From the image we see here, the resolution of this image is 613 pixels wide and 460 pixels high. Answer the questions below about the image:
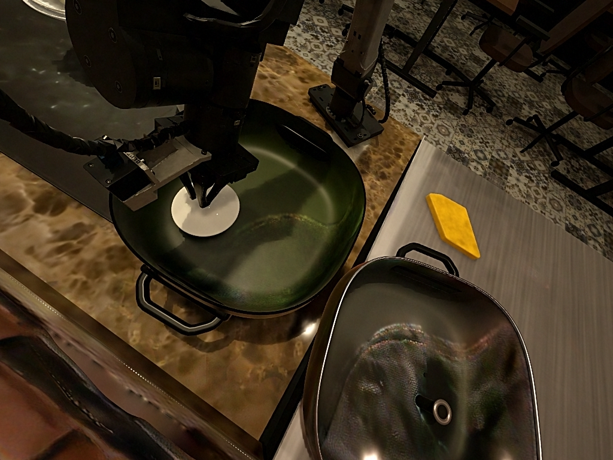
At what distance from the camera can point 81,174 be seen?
0.40 metres

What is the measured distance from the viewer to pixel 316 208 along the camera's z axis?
0.43 metres

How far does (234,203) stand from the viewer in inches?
13.93

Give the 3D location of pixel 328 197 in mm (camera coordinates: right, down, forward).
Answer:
(43, -62, 442)

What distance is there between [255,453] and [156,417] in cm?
13.1

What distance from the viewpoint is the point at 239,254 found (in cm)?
36.3

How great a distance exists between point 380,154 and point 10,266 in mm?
719

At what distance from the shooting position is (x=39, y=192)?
38.3cm

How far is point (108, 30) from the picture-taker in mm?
121

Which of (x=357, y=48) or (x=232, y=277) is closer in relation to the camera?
(x=232, y=277)

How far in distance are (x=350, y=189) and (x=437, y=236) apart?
0.31 m

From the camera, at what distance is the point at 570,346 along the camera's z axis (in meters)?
0.54

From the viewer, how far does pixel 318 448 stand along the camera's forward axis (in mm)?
235

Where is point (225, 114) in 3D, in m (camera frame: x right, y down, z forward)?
(-0.079, -0.113, 0.222)

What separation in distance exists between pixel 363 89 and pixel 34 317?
0.64 meters

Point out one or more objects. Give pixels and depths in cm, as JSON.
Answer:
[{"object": "yellow slab", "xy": [447, 218], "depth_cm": 57.6}, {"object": "cooker pot", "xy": [328, 318], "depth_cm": 30.8}]

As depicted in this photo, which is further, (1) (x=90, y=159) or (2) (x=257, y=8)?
(1) (x=90, y=159)
